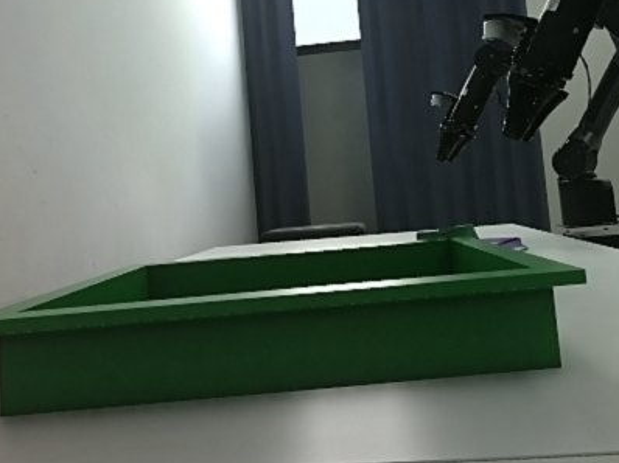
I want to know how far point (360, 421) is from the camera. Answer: 30.3cm
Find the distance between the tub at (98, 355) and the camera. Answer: 36.1cm
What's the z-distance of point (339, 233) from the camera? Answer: 184.8cm
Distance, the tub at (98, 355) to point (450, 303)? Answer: 20.1cm
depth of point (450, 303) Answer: 35.1cm
